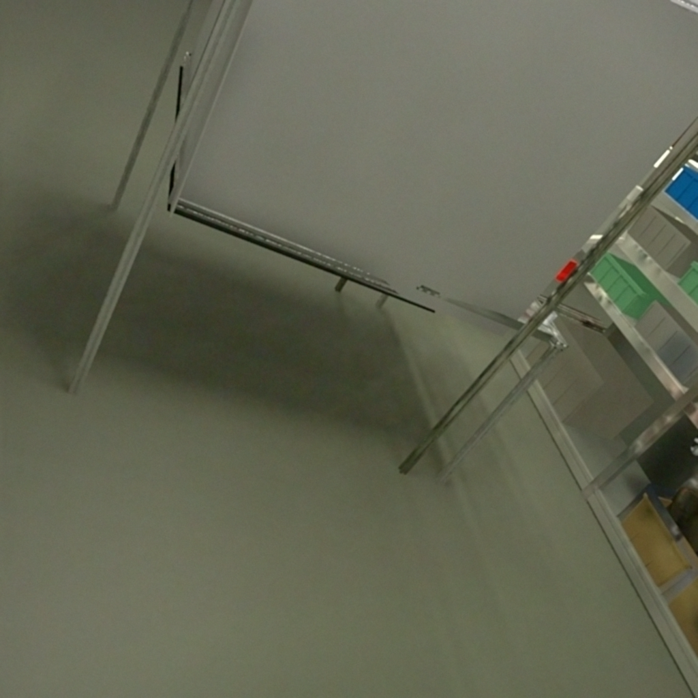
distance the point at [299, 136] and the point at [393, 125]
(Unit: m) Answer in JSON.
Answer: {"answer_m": 0.24}
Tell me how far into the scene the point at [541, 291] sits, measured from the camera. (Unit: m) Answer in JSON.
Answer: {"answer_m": 2.10}
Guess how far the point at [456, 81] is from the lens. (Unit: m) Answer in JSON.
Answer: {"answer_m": 1.64}
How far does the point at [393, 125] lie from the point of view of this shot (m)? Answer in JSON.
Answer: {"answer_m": 1.70}
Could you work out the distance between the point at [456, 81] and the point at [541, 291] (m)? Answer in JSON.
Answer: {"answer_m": 0.75}
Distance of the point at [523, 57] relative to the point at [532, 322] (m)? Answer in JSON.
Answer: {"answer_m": 0.83}
